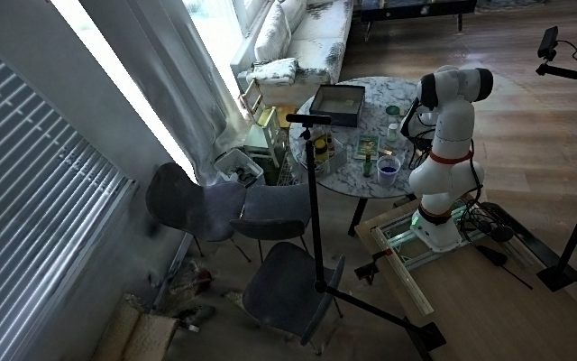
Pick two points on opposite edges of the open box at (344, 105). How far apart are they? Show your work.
Real size ≈ 33.3 cm
Edge pixels: (312, 102), (363, 107)
Apparent size = √((363 - 312)² + (107 - 102)²) = 51 px
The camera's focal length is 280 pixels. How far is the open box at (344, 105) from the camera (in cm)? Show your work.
Depth = focal length · real size / apparent size = 280 · 33.3 / 51 = 182.8 cm
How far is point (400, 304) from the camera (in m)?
1.194
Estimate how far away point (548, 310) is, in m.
1.082
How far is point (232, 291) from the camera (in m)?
2.076
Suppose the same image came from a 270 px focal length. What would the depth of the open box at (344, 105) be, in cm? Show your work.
Depth = focal length · real size / apparent size = 270 · 33.3 / 51 = 176.3 cm
